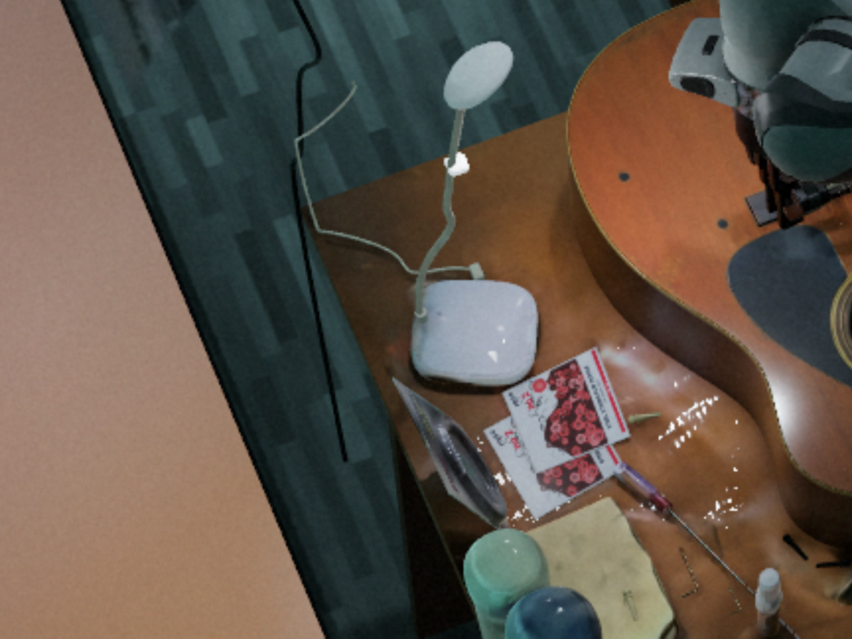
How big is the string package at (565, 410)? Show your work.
True span ≈ 9.0 cm
Edges: (518, 429), (613, 392)
Span in pixels = √((613 - 518)² + (429 - 392)²) = 102 px
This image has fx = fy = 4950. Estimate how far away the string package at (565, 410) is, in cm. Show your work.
Distance = focal length × true span / span in pixels = 4950 × 9.0 / 102 = 436.8 cm
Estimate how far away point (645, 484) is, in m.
4.266
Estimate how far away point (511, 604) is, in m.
4.058
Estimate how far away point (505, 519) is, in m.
4.245
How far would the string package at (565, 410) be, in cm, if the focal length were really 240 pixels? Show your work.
Distance = focal length × true span / span in pixels = 240 × 9.0 / 102 = 21.2 cm
